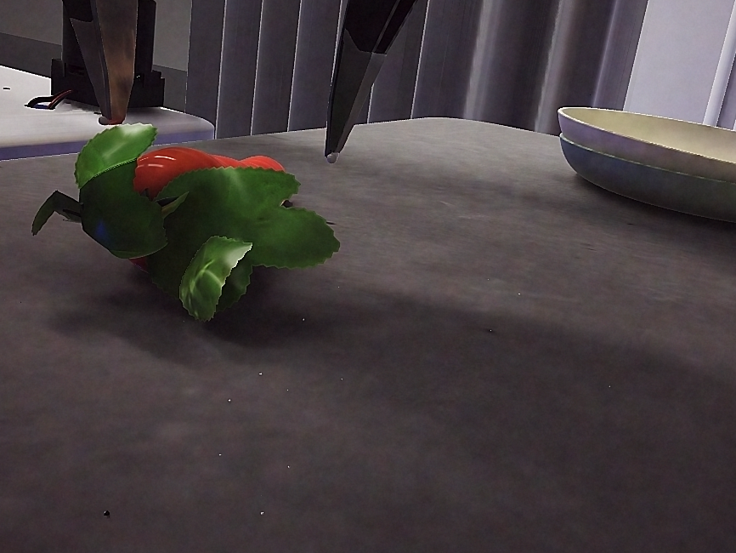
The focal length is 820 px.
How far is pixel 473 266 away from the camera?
32.2 centimetres

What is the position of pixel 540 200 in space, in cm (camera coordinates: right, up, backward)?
(9.8, 4.3, -46.8)

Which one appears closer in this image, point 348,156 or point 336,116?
point 336,116

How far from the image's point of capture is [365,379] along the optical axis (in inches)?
8.31

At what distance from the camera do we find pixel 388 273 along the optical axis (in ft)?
0.98

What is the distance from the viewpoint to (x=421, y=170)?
1.659 ft

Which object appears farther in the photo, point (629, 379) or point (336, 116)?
point (336, 116)

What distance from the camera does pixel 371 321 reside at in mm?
251

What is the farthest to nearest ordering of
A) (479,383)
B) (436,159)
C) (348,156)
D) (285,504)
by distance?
1. (436,159)
2. (348,156)
3. (479,383)
4. (285,504)

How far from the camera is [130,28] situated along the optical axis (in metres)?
0.28

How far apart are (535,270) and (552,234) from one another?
6.9 cm

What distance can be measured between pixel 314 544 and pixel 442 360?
94 mm

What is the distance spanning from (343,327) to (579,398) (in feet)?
0.23

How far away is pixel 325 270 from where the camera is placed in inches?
11.47

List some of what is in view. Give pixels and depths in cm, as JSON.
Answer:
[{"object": "green plate", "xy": [724, 197], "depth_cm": 44.8}, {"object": "carrot", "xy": [134, 201], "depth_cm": 21.0}]

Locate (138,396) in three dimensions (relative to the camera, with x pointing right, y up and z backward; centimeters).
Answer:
(-5.2, -2.7, -18.6)

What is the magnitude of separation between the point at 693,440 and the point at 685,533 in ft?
0.15

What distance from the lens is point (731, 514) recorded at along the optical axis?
0.562ft
